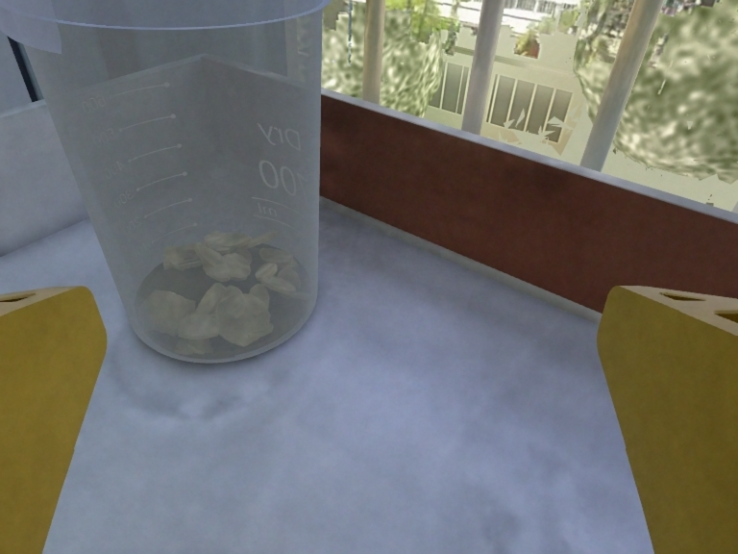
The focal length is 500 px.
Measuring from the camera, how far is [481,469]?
6.91 inches

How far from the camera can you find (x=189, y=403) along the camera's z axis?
0.624 feet

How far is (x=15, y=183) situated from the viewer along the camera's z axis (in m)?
0.24

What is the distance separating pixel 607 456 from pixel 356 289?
129 millimetres

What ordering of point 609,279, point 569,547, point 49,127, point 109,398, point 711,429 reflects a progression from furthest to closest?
point 49,127, point 609,279, point 109,398, point 569,547, point 711,429

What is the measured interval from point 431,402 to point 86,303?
13.8 centimetres

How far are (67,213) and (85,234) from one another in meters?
0.01

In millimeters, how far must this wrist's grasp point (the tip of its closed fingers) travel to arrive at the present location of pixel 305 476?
98

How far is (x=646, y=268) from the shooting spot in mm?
212

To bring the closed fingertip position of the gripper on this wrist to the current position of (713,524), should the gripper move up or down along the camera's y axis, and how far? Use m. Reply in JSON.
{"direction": "down", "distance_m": 0.026}

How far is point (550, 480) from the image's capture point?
0.17m

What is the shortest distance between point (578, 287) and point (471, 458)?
0.10m

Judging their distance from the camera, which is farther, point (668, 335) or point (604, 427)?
point (604, 427)

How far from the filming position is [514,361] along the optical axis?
217mm

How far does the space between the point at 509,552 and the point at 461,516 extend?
1.7cm

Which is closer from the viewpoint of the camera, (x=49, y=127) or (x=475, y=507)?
(x=475, y=507)

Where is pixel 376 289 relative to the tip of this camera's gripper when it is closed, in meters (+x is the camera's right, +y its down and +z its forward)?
(0.007, 0.000, 0.154)

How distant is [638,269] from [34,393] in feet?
0.71

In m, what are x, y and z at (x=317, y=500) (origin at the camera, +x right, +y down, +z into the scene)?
(-0.017, 0.073, 0.164)

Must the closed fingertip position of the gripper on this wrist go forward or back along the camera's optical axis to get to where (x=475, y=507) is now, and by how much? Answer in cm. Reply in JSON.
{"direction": "forward", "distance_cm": 6.9}

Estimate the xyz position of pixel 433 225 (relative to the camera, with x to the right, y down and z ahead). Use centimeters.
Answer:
(3.4, -2.7, 26.5)

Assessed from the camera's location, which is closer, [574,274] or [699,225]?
[699,225]

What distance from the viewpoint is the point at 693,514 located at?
0.07 meters

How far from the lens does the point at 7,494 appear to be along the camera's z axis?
0.231ft

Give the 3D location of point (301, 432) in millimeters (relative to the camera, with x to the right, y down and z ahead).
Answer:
(-25, 57, 183)

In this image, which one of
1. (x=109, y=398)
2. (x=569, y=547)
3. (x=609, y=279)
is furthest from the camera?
(x=609, y=279)

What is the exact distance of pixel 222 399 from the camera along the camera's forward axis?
192mm
